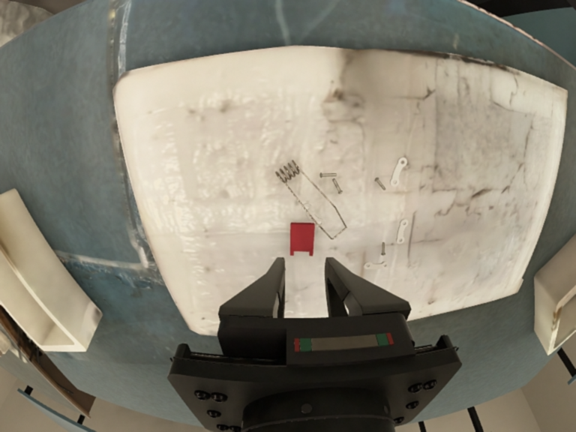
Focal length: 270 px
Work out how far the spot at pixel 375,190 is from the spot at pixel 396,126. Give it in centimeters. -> ~4.6 cm
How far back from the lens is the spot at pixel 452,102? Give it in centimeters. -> ~14.8 cm
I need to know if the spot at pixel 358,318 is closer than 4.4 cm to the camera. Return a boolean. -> False
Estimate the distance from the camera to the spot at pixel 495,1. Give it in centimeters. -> ~19.0 cm
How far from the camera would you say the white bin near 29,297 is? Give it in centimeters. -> ~25.1 cm
